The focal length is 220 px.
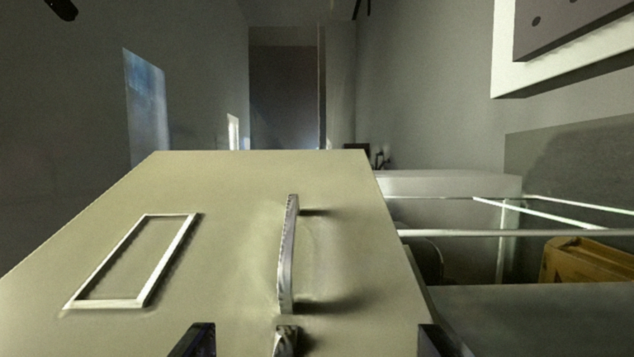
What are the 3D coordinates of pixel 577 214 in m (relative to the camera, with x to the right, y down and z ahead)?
(1.075, 0.148, 0.915)

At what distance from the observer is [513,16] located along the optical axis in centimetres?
20.2

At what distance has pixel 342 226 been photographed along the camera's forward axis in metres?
0.200

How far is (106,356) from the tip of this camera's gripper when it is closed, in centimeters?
12.6

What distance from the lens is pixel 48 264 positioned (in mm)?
169

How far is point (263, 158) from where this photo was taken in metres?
0.300

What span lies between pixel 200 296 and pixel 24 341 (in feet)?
0.310

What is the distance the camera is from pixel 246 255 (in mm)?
175

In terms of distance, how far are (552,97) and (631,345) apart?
1.067 m

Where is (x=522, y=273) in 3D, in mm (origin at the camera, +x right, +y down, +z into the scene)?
(1075, 493, 1157)

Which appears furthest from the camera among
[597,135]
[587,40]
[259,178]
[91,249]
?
[597,135]

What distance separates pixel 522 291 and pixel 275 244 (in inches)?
24.81

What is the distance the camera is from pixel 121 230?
196 mm

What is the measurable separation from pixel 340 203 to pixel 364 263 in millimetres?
69

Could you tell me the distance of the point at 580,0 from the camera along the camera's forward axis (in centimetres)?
14.0

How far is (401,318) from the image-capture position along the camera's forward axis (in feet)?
0.454

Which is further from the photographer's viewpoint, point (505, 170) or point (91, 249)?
point (505, 170)

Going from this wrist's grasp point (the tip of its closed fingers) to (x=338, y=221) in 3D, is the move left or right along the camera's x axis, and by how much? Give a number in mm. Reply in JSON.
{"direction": "right", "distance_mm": 20}

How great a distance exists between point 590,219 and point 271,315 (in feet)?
4.353

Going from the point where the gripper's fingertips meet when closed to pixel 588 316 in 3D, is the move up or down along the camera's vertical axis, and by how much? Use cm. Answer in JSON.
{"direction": "down", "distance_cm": 20.3}

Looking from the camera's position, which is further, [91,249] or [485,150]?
[485,150]

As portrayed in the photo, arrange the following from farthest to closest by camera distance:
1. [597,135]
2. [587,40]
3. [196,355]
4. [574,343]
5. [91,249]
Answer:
[597,135]
[574,343]
[91,249]
[587,40]
[196,355]

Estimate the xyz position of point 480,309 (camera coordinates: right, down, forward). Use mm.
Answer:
(329, 264, 447)

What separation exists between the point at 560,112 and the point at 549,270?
2.219ft

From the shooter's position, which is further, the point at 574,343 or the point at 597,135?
the point at 597,135

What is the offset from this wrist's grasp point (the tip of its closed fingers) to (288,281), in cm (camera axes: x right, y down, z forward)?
(-1.6, 0.0, 4.2)

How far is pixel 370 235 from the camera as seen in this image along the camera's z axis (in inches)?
7.57
